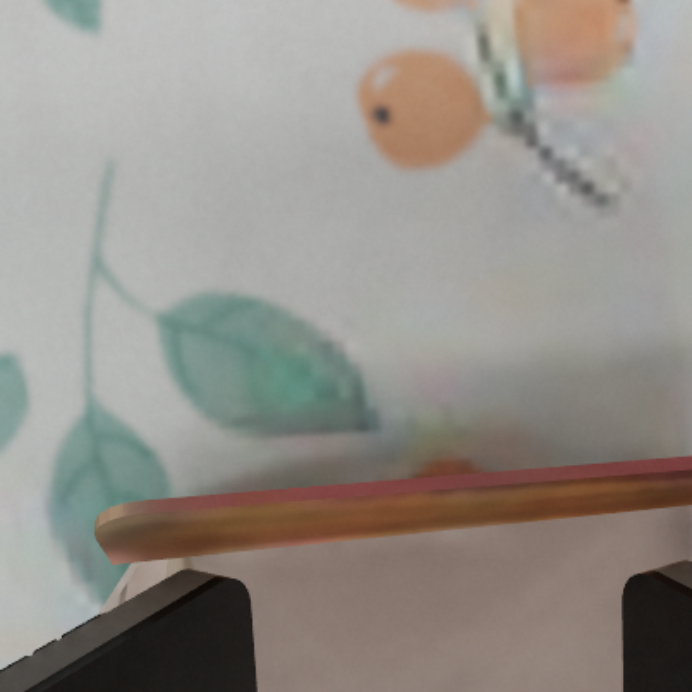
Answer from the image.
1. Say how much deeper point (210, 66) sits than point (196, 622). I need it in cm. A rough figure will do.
Around 8 cm.
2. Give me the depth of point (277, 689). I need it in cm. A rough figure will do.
Around 23 cm.
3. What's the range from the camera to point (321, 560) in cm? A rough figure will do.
Around 23 cm.
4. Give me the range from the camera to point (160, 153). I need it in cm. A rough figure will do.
Around 21 cm.
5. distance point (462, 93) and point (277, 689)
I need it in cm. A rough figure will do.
Around 12 cm.
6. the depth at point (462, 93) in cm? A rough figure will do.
Around 20 cm.
